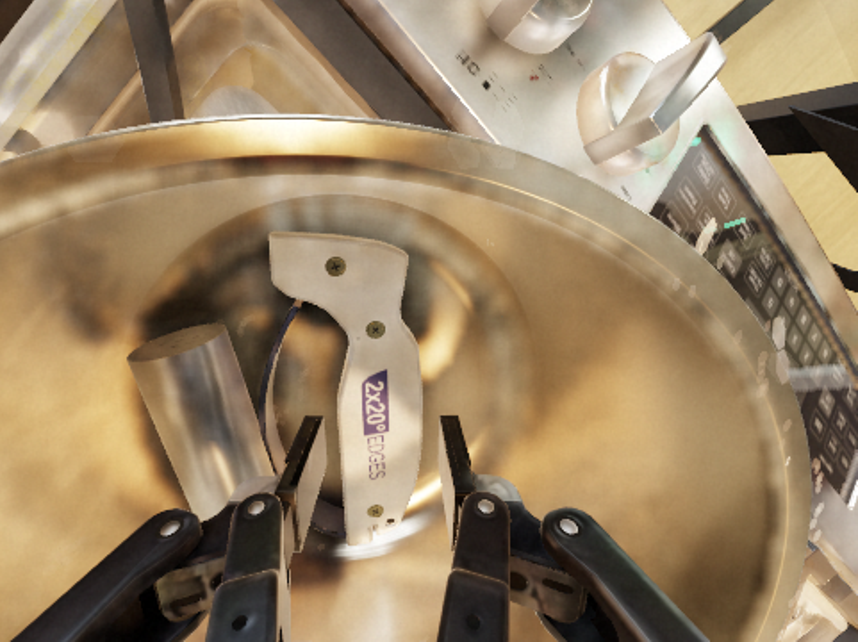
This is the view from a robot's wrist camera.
(1) Is pixel <59, 82> beyond where the jaws end up after a 3 cm advance along their pointing direction?
A) No B) Yes
Solution: B
(2) The range knob near <609, 104> or the knife sharpener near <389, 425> — which is the hand nearer to?
A) the knife sharpener B) the range knob
Solution: A
(3) Measure how far pixel <377, 25> is from the gripper's fingertips.
A) 16.3 cm B) 31.4 cm
Solution: A
(4) Project the fingertip-to-pixel <157, 8> vector onto the approach axis: how long is it?
A) 3.4 cm B) 6.4 cm C) 1.8 cm
Solution: C
(5) How much lateral travel brings the tool tip in line with pixel <59, 82>?
A) 13.4 cm left B) 13.4 cm right
Solution: A
